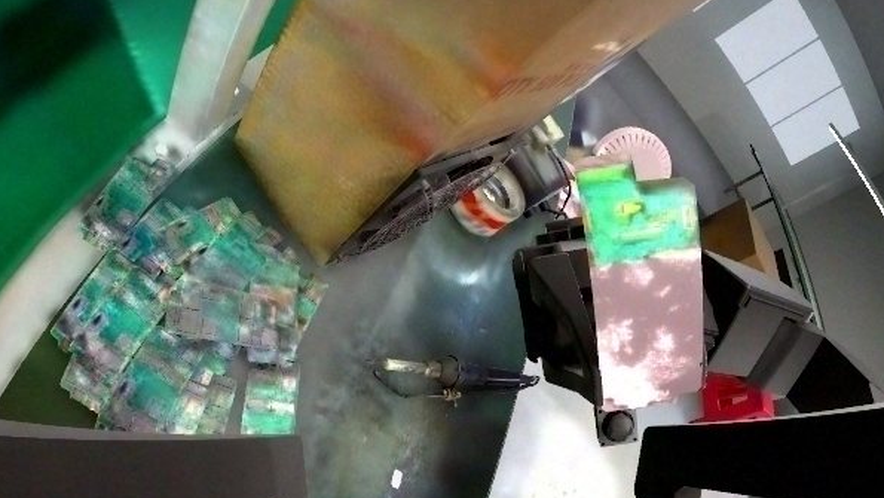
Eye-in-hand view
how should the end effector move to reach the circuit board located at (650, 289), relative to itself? right 2.6 inches / up 1.1 inches / forward 2.6 inches
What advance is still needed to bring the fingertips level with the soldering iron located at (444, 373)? 11.9 inches
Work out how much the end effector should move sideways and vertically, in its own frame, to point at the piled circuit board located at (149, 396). left 7.3 inches / down 1.9 inches
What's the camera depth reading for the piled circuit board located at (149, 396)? 9.8 inches
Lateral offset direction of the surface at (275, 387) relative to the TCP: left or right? left
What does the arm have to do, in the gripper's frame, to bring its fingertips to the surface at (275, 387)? left 4.6 inches / down 2.3 inches / forward 9.1 inches
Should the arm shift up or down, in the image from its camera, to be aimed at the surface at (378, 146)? up
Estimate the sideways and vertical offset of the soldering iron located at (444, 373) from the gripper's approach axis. right 0.4 inches / down 2.5 inches
